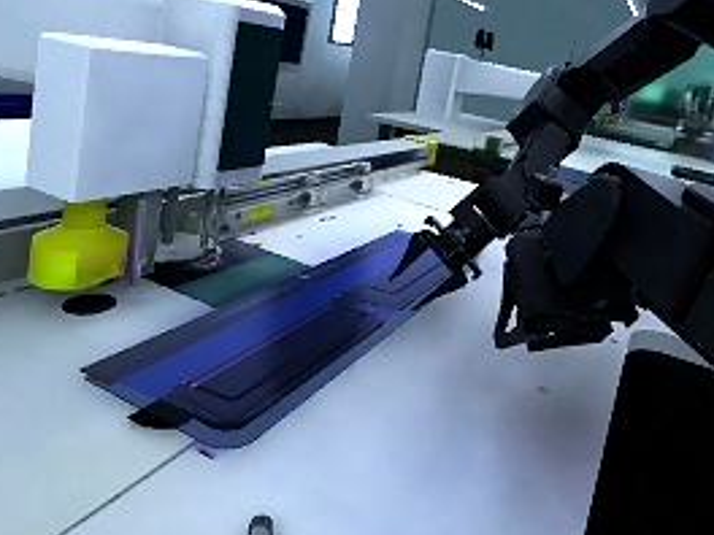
[request] Kindly provide the distance between the blue tray located at (225, 403) and the point at (658, 247).
[reply] 39.5 centimeters
[request] Please tell me the depth of the blue tray located at (225, 403) as seen from the camera.
[reply] 57.3 centimeters
[request] Which is at a greater distance from the camera, the point at (220, 22) or the point at (658, 247)?
[reply] the point at (220, 22)
[request] Which is closer to where the photo was taken from, the point at (68, 98) or the point at (709, 449)?
[reply] the point at (68, 98)
[request] Order the point at (136, 17) and the point at (631, 406) by distance to the camera: which is closest?
[reply] the point at (136, 17)
[request] How far into the scene is the point at (590, 322), counting from the camera?
[reply] 43.9 centimeters
[request] Work out how far the point at (136, 17) is from the point at (68, 98).
[reply] 22.4 centimeters
